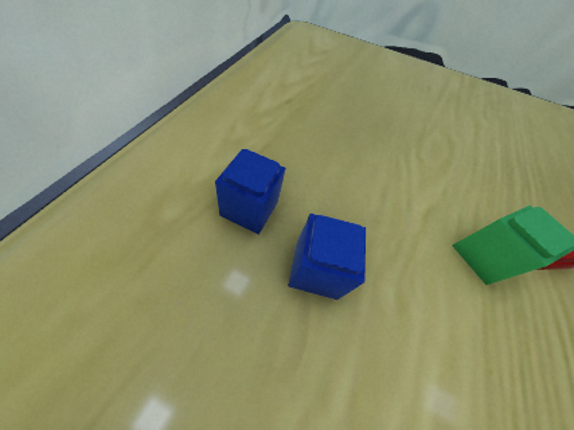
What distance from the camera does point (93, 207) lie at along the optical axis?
154 millimetres

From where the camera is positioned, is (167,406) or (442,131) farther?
(442,131)

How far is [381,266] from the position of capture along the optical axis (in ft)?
0.557

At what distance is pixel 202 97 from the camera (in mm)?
236

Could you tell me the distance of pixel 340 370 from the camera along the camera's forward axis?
5.20 inches

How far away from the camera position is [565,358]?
0.159 metres

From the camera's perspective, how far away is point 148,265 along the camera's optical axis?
0.141 m

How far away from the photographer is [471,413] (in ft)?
0.438

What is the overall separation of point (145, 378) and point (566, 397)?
0.749 feet

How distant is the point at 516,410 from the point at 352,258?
124 millimetres

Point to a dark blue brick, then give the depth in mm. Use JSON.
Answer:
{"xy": [321, 242], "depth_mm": 122}

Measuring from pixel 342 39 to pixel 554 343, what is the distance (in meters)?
0.397

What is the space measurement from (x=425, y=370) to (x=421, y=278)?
5.4 centimetres

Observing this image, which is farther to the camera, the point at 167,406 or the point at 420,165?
the point at 420,165

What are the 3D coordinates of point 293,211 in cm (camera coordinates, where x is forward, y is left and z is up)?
(18.1, -0.4, 0.3)

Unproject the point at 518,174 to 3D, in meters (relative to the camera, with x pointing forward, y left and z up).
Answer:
(0.249, -0.219, 0.039)

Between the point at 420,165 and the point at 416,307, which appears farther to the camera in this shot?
the point at 420,165

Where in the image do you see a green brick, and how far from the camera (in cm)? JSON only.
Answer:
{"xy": [502, 253], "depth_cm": 16.2}

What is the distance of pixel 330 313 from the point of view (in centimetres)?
14.7
